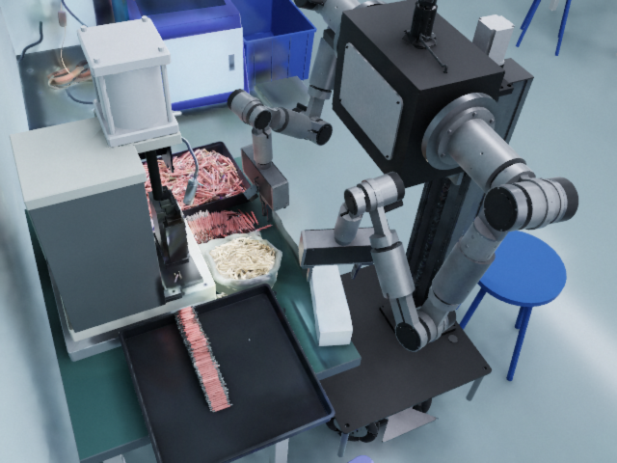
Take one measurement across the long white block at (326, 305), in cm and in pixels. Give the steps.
Physical size ≈ 7.6 cm
Edges: (313, 307), (346, 303)
Size in pixels = sqrt((346 - 313)^2 + (307 - 303)^2) = 33 px
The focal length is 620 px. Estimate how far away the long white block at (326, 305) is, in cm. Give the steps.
Distance = focal length * physical size / size in pixels = 620 * 7.6 / 33 = 142.8 cm
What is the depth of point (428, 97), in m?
1.05
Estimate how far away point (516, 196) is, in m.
0.93
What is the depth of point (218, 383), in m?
1.23
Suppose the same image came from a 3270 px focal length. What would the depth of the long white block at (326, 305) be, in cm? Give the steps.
Distance = focal length * physical size / size in pixels = 3270 * 7.6 / 33 = 753.1 cm
